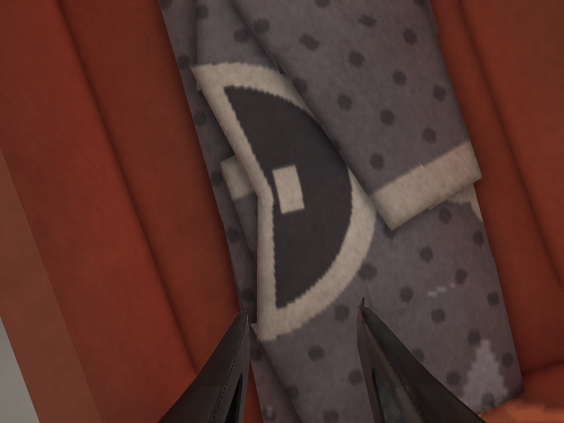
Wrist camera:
**distance from point (451, 103) to point (129, 377) (centimetres)? Digits only.**
21.5

**distance from point (364, 55) to point (115, 141) (centimetres)? Digits only.**
15.8

**distance from point (363, 164) to point (452, 357) (centimetres)? Digits only.**
12.0

**the depth at point (363, 164) (centimetres)? Digits only.**
13.6

**Work out how far point (115, 141) is from the camera's viewpoint. (in centimetres) Digits only.**
16.1

**what is distance of point (129, 377) to the camera
(in centimetres) Digits only.**
11.2

**please estimate depth for point (451, 103)
(in centimetres) Digits only.**
14.6

**Find the distance between point (452, 357) and the camera. (in centimetres) Digits only.**
14.4

